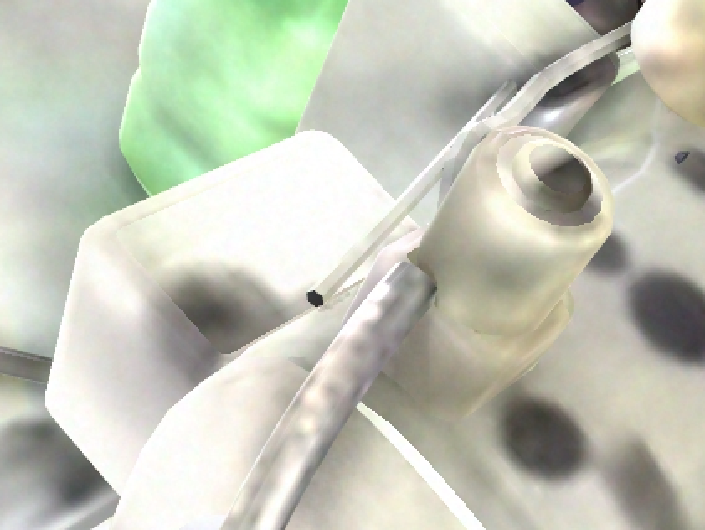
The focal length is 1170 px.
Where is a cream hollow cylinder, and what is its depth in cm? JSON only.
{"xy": [560, 208], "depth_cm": 13.2}
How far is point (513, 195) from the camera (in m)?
0.131
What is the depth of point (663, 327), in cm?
17.9
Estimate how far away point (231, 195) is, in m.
0.206
